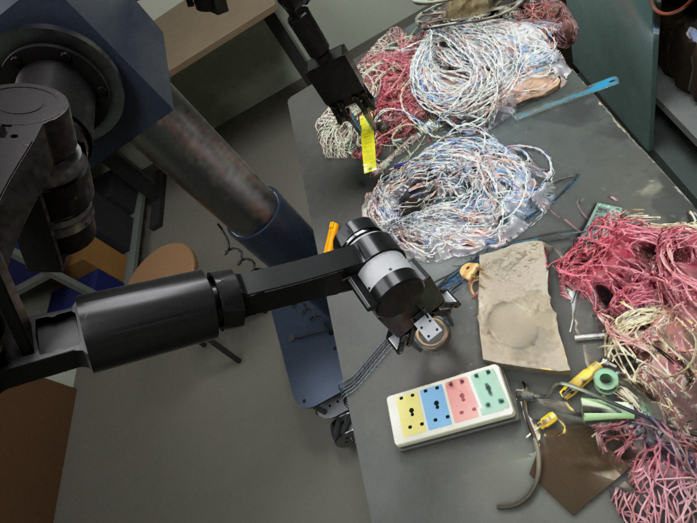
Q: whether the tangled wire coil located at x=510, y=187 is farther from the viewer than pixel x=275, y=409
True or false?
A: False.
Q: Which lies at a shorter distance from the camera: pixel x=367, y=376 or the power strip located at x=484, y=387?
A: power strip located at x=484, y=387
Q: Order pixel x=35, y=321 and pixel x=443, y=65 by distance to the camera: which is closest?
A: pixel x=35, y=321
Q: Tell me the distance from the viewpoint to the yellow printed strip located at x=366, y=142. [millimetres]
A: 1131
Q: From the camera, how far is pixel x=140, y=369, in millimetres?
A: 2317
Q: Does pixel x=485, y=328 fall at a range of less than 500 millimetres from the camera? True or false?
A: False.
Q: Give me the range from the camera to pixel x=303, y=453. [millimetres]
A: 1719
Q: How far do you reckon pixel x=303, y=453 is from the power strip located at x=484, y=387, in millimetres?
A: 1125
